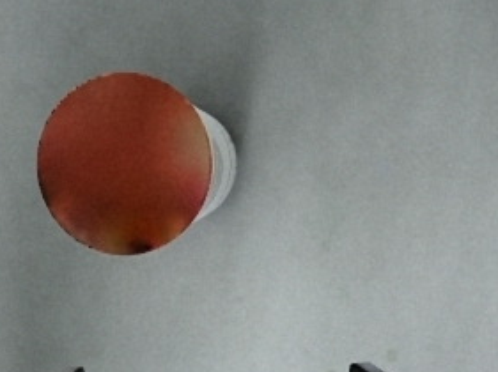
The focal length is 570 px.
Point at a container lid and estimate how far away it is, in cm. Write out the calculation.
Position in the image: (94, 163)
Edges: (62, 100), (187, 226)
Apparent size = sqrt((187 - 62)^2 + (226 - 100)^2) = 177 px
Physical size: about 7.5 cm
Depth = focal length * physical size / apparent size = 570 * 7.5 / 177 = 24.2 cm
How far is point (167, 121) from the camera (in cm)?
23.1
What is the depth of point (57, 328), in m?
0.378
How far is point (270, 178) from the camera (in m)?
0.356
